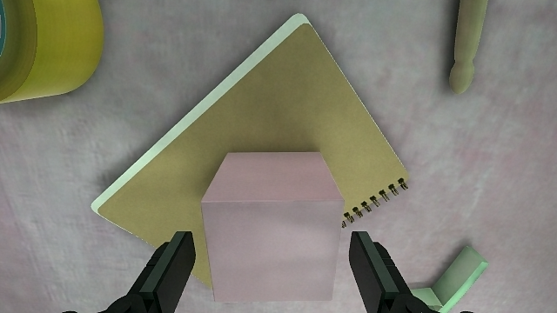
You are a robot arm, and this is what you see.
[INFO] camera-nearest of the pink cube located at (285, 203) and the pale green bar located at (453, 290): pink cube
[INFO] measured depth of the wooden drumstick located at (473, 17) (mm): 138
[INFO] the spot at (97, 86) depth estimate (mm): 164
